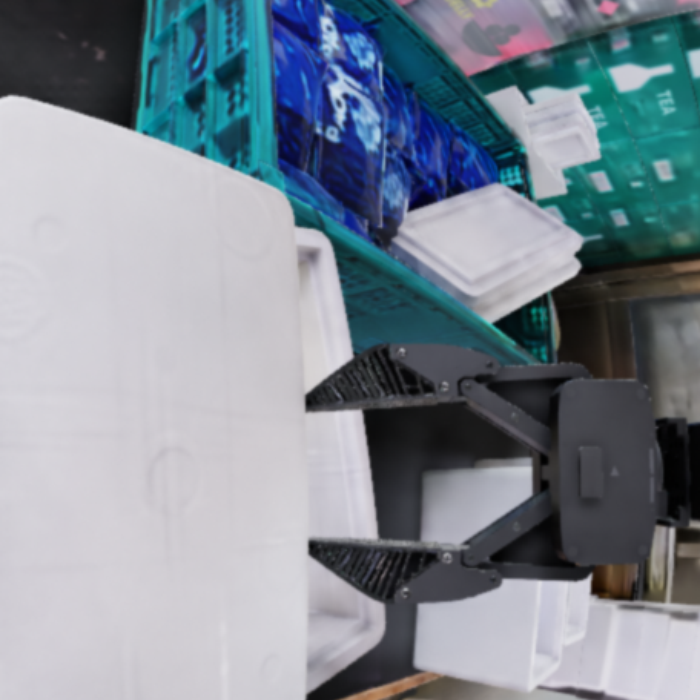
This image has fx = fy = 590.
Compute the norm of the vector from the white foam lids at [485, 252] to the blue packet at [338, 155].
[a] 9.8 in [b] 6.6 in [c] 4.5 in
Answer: [a] 9.8 in
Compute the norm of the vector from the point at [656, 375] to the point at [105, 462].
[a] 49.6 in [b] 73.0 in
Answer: [b] 73.0 in
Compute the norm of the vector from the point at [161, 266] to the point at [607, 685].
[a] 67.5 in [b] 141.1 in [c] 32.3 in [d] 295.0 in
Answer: [a] 67.5 in
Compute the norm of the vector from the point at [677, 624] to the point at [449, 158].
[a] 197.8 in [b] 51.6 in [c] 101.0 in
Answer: [b] 51.6 in
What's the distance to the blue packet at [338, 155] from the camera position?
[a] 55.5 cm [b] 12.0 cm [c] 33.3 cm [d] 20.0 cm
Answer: [a] 55.5 cm
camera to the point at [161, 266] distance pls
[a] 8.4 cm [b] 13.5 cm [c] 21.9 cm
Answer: [c] 21.9 cm
